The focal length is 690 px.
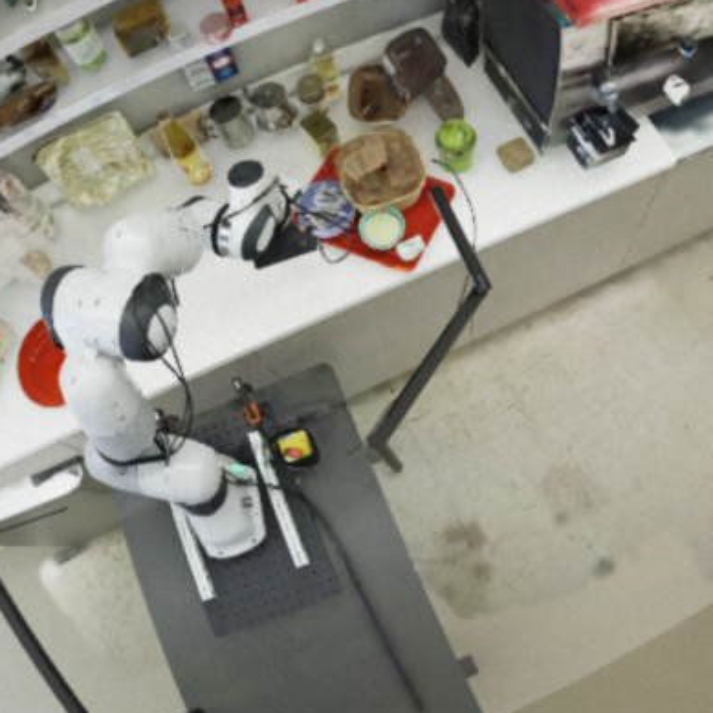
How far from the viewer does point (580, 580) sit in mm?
2183

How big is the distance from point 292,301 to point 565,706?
1616mm

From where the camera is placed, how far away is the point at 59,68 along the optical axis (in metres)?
1.309

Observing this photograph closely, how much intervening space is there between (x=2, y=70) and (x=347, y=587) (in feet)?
4.319

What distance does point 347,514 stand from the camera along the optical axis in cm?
146.8

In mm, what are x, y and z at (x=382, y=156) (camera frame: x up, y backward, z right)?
(481, -1619, 55)

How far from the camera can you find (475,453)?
2.368m

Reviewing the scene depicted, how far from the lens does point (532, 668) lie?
2.126 meters

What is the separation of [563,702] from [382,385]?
1.292 meters

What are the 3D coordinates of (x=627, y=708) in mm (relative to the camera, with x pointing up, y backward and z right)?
(-1233, -2025, 860)

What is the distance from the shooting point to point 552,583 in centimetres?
219.7

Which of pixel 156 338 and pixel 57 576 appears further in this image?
pixel 57 576

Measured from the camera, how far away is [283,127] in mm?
1759

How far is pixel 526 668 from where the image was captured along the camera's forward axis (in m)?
2.130

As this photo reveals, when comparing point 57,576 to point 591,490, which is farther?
point 57,576

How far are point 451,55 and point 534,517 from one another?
152.3cm
